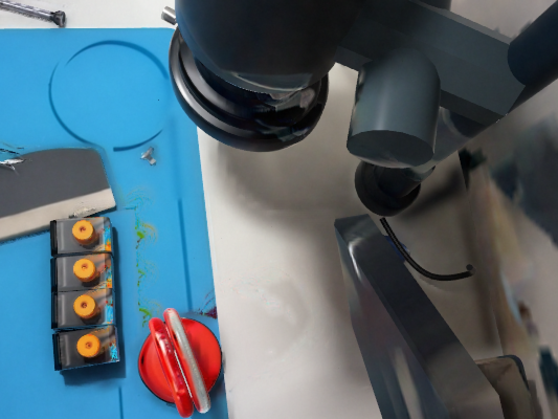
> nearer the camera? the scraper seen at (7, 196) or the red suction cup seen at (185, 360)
red suction cup
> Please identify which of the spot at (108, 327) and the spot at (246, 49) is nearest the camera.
spot at (246, 49)
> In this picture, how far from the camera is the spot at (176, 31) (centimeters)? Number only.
32.9
